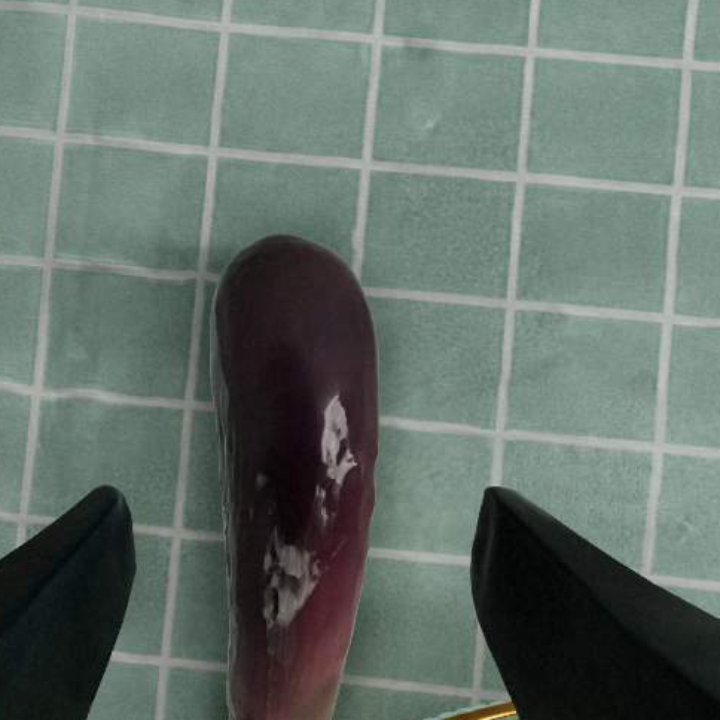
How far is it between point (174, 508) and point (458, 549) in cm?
8.7

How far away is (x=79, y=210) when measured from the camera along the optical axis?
0.575 feet

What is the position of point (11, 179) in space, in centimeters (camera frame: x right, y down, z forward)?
(-10.8, -5.5, 17.4)

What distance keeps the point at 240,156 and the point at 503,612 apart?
14.8cm

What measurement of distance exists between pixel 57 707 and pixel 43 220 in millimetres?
145

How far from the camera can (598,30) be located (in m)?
0.198

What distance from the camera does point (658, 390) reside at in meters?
0.188

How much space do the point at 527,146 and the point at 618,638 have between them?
0.156 metres

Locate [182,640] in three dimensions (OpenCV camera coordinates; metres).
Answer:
(-0.054, 0.085, 0.165)

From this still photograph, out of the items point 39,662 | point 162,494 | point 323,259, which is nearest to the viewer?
point 39,662

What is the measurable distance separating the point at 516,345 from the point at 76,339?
134mm

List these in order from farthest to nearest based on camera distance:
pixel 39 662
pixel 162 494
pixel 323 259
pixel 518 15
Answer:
pixel 518 15 → pixel 162 494 → pixel 323 259 → pixel 39 662

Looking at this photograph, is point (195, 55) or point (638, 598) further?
point (195, 55)

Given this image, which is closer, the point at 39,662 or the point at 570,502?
the point at 39,662

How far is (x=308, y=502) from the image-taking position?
0.133 m

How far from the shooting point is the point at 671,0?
0.201 metres

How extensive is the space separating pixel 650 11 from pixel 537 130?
50 mm

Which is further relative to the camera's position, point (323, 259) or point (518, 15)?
point (518, 15)

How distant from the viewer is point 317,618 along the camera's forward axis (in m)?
0.137

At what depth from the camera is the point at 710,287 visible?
19.3cm

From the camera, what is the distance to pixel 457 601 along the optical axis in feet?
0.574

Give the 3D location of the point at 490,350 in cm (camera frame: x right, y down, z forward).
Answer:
(3.8, -0.2, 18.3)

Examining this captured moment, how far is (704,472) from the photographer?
18.6cm
